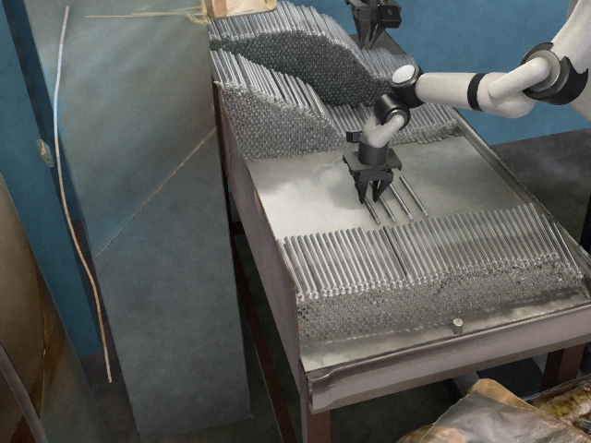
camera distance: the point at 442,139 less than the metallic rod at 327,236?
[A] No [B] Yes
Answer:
A
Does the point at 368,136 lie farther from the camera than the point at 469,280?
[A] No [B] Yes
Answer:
B
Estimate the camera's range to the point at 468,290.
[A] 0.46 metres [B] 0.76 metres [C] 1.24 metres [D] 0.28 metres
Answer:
C
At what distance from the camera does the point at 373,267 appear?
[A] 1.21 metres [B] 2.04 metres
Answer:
A
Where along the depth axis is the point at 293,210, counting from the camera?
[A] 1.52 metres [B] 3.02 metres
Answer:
A
